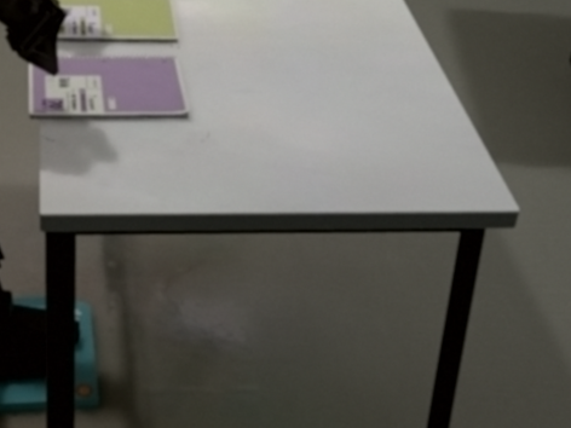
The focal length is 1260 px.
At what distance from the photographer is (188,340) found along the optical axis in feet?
8.98

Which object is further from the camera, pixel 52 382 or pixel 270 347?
pixel 270 347

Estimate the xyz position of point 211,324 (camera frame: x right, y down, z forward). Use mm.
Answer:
(-165, 246, 2790)

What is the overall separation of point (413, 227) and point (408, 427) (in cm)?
78.8

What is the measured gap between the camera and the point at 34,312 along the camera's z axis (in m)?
2.64

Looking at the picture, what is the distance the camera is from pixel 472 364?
277.5 centimetres

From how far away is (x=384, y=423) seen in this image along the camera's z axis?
8.494 feet

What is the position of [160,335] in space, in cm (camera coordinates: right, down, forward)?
(-27.3, 26.6, 274.0)

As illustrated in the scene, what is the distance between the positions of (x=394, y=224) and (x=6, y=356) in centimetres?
98.2

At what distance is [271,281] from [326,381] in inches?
13.94

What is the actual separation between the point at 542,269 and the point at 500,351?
1.170 ft

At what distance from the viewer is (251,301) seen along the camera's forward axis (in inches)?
113.12

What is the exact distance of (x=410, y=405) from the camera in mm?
2643

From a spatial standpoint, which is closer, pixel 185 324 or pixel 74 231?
pixel 74 231

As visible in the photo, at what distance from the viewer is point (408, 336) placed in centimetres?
283.0

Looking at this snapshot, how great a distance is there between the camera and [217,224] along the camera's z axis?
6.092 feet

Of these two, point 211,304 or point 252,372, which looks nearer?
point 252,372
